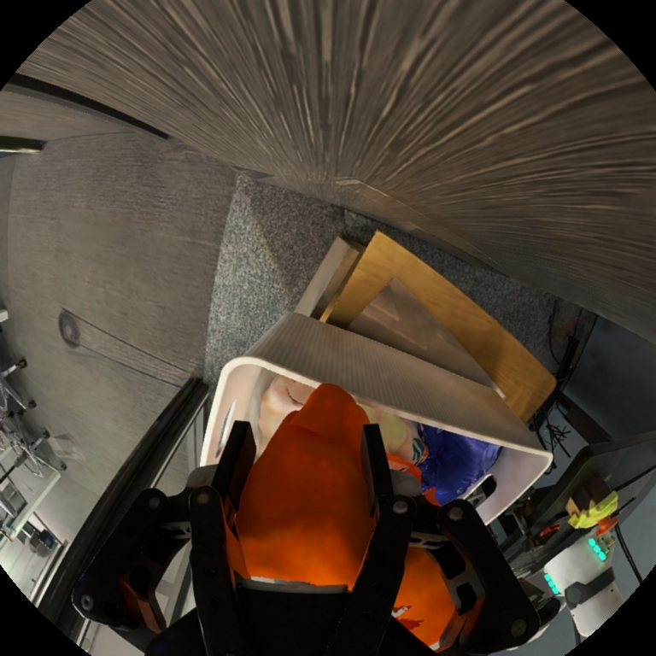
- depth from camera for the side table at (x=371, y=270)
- Approx. 32.9 cm
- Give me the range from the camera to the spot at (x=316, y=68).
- Approx. 11.0 cm
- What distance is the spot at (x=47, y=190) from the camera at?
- Approx. 79.2 cm
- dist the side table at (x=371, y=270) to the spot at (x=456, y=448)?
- Approx. 25.3 cm
